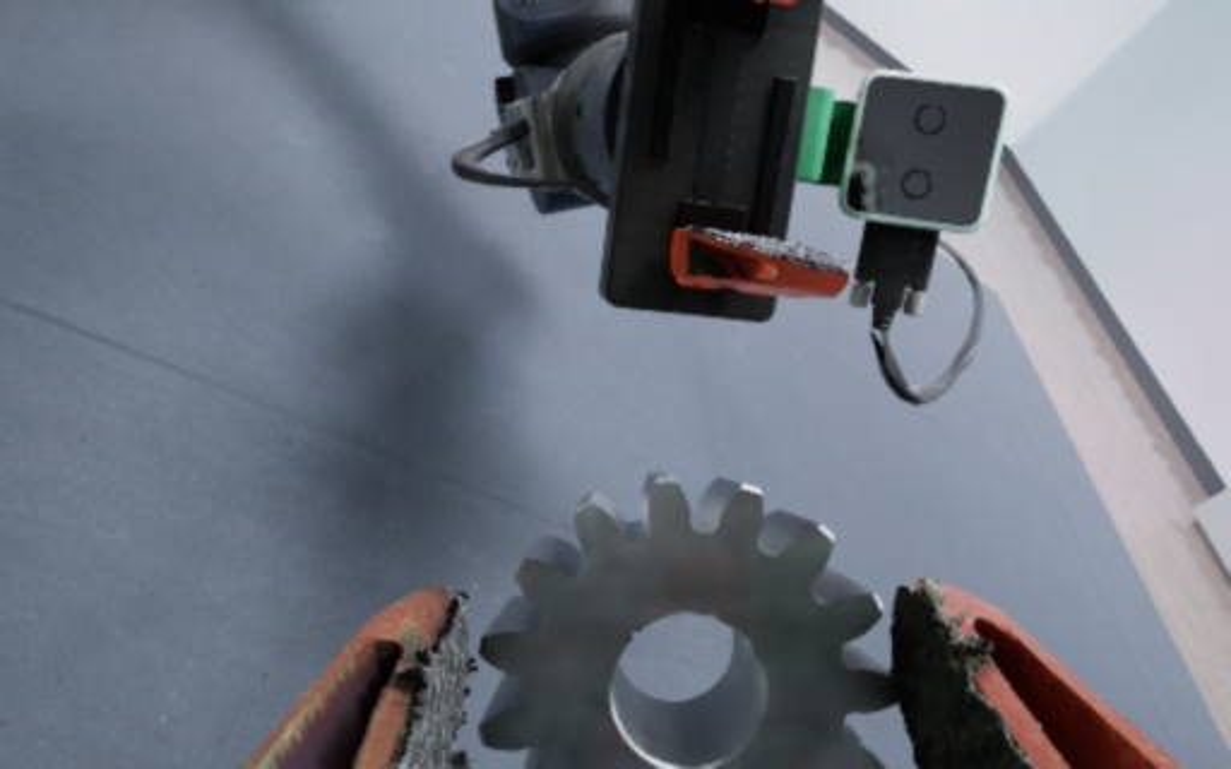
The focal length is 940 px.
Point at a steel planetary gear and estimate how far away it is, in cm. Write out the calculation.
Pixel: (777, 587)
Endpoints: (493, 620), (877, 620)
Apparent size = 877 - 493 = 384 px
Physical size ≈ 4.0 cm
Depth = focal length * physical size / apparent size = 940 * 4.0 / 384 = 9.8 cm
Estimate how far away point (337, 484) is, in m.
0.34
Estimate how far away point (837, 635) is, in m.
0.09
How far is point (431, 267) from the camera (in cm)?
44.8
